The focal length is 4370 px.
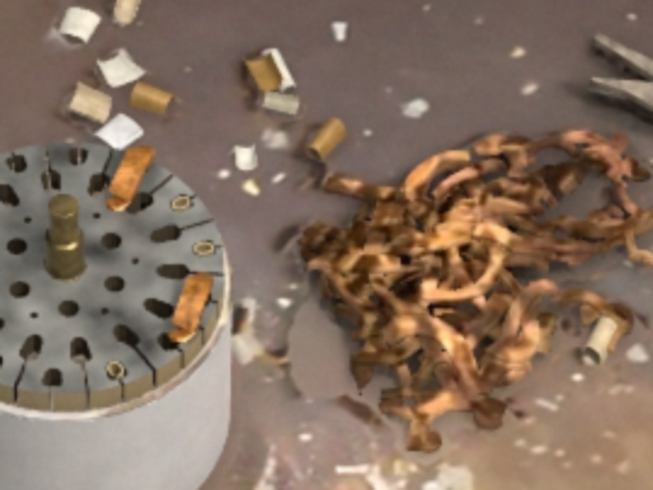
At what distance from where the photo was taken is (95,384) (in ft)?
5.525

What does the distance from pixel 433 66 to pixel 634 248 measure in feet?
0.437

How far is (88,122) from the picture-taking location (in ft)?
6.206

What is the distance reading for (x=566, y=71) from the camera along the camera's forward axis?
6.289ft

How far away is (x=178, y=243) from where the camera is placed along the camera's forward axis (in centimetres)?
172.7

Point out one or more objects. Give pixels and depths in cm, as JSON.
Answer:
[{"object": "grey slotted stator disc", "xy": [81, 272], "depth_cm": 171.7}]

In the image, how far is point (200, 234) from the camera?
1.731 meters

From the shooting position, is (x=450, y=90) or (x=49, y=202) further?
(x=450, y=90)

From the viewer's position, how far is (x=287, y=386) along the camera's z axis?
1807 millimetres

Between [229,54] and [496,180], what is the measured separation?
143mm

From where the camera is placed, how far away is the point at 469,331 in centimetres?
180.6

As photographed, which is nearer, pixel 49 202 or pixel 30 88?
pixel 49 202

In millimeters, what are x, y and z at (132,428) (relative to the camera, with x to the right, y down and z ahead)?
(-76, 71, 1703)

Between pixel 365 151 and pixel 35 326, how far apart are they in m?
0.238

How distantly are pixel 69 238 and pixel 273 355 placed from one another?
15.0 cm

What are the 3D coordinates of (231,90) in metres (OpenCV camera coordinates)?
(-0.041, -0.067, 1.905)

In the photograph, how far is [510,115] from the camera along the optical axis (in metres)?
1.901
